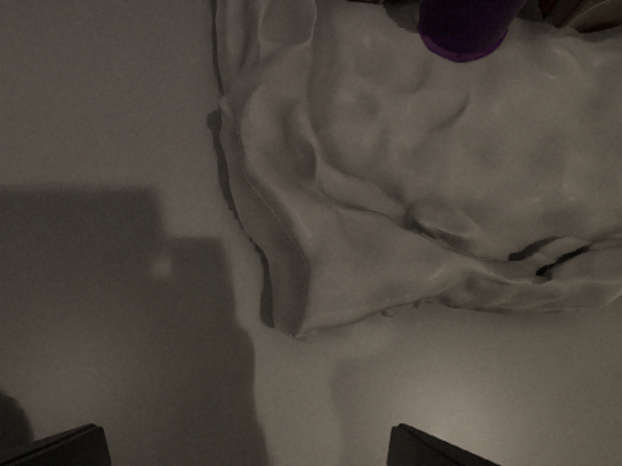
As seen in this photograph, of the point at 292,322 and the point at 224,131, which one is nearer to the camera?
the point at 292,322

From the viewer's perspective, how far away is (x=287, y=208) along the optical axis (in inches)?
7.08

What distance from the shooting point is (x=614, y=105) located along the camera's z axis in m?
0.241

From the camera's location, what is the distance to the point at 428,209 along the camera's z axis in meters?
0.211

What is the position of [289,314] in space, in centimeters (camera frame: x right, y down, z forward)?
(-0.8, 2.9, 19.0)

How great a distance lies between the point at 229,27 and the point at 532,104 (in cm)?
14.2

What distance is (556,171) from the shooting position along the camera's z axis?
23.1cm

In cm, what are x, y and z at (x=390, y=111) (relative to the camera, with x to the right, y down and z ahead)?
(3.6, -5.6, 23.9)

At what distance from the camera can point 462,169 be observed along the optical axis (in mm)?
233

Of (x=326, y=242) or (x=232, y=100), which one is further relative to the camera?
(x=232, y=100)

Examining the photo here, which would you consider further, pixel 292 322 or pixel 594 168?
pixel 594 168

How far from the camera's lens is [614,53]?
24.9 cm

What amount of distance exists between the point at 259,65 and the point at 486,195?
11.4 centimetres

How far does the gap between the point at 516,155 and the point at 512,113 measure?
20mm

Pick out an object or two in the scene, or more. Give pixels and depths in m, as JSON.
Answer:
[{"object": "purple container", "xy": [478, 19], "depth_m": 0.221}]

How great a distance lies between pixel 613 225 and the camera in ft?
0.726

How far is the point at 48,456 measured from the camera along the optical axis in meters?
0.074
